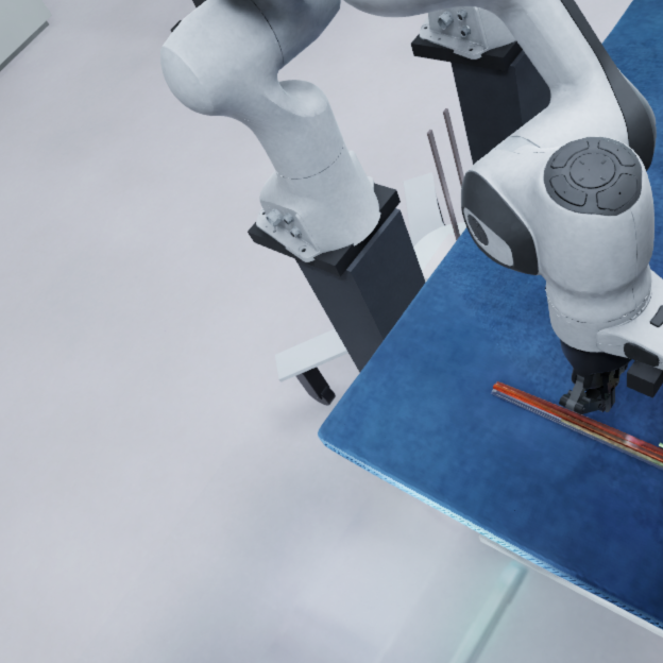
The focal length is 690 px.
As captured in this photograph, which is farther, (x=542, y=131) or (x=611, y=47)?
(x=611, y=47)

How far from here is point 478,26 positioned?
1.253m

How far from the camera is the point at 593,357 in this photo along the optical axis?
0.638 m

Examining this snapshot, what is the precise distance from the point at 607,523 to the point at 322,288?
662 millimetres

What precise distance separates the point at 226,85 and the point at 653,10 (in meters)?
0.807

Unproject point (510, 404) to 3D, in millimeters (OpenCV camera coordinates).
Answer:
(231, 94, 878)

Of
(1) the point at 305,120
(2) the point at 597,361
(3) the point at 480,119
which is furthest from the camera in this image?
(3) the point at 480,119

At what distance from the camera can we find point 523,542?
2.517 feet

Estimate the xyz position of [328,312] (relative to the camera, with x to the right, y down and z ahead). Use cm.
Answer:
(-0.4, -3.3, 132.3)

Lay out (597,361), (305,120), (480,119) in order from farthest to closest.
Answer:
(480,119) → (305,120) → (597,361)

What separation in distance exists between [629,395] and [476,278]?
0.287 meters

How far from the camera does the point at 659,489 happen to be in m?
0.751

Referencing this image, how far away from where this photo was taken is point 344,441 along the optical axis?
3.052ft

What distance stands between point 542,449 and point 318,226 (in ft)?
1.596

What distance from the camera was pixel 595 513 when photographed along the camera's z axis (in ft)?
2.489

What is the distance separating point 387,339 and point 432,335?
0.222 ft

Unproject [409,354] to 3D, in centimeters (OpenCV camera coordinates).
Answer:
(11.1, 3.3, 97.9)

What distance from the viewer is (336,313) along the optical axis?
1.303m

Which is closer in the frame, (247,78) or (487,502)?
(487,502)

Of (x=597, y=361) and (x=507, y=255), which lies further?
(x=597, y=361)

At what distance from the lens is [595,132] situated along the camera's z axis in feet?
1.922

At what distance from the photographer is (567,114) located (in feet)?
1.956

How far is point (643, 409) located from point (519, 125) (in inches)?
29.21
